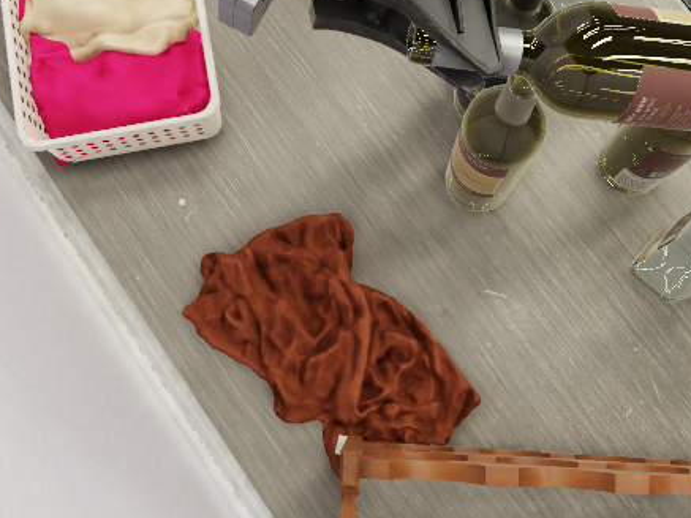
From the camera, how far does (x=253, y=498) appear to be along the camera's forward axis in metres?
0.876

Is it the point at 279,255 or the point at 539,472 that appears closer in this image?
the point at 539,472

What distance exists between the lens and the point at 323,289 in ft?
2.830

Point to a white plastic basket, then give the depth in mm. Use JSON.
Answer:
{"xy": [37, 139], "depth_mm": 882}

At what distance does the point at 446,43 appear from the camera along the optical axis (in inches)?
19.97

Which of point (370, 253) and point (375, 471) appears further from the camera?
point (370, 253)

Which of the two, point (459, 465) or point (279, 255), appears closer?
point (459, 465)

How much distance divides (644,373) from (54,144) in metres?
0.659

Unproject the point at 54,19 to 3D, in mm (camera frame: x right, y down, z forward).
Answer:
(-303, -250, 875)

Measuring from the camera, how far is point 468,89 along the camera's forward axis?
0.542 meters

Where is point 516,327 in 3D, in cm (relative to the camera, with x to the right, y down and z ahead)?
(18.4, 7.4, 89.0)

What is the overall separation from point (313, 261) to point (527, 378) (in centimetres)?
25.9

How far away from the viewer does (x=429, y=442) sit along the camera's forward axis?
86.1 cm

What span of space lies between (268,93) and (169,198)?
0.530 feet

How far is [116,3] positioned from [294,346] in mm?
414

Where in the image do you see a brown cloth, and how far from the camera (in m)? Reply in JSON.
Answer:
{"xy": [343, 340], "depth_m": 0.851}

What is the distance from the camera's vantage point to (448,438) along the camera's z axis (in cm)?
86.0

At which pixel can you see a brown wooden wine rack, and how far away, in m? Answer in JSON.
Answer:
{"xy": [576, 472], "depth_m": 0.625}

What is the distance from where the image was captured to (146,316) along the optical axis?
900mm

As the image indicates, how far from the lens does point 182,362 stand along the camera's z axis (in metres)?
0.890
